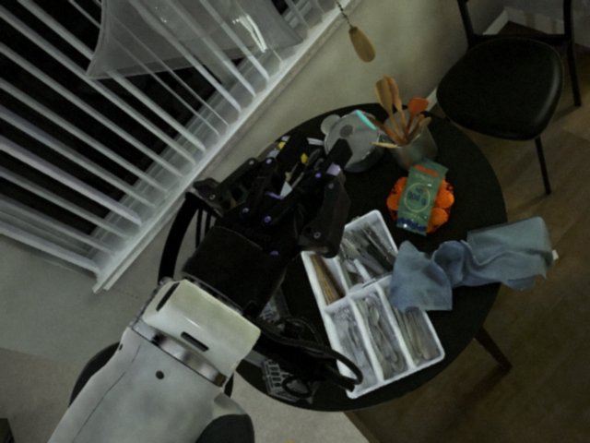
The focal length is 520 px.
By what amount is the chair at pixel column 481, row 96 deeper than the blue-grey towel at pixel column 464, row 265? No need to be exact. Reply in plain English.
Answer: The front-to-back separation from the blue-grey towel at pixel column 464, row 265 back to the chair at pixel column 481, row 96 is 2 feet.
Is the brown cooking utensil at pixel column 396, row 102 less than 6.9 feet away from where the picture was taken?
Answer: Yes
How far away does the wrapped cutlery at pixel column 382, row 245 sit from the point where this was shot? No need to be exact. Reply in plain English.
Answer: Relative to the camera, the wrapped cutlery at pixel column 382, row 245 sits at a depth of 5 feet.
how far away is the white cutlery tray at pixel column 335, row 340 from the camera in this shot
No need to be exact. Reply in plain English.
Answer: The distance between the lens and the white cutlery tray at pixel column 335, row 340 is 5 feet.
